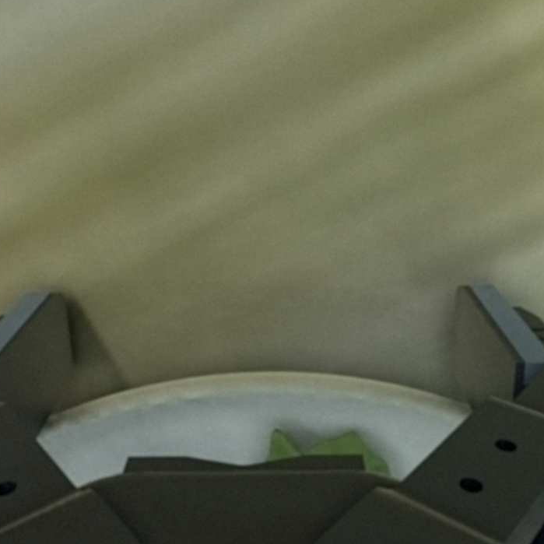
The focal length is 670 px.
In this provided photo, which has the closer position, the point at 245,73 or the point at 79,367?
the point at 245,73

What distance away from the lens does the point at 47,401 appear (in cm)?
13.7

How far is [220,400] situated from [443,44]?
0.293 ft

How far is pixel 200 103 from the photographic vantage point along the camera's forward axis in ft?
0.44

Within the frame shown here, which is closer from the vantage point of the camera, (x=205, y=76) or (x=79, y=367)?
(x=205, y=76)

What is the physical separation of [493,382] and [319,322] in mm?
43

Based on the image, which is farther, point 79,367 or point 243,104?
point 79,367

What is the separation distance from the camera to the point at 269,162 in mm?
140

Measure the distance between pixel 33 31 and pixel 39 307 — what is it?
0.182 ft

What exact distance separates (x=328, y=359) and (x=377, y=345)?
0.01 m

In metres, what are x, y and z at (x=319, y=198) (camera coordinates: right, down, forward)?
(0.010, -0.016, 0.143)

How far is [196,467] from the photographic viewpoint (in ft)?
0.29

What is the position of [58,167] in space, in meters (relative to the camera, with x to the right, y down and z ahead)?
(-0.045, -0.022, 0.140)

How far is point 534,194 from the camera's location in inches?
5.65

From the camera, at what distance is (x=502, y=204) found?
0.14 metres

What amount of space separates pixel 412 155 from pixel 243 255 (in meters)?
0.04

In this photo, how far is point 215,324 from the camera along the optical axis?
6.02 inches

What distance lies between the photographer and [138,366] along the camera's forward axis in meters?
0.16

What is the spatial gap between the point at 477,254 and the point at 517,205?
1.3 centimetres

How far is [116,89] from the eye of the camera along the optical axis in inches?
5.28

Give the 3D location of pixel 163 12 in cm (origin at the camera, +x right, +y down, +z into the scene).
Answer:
(-2.2, -5.2, 12.9)
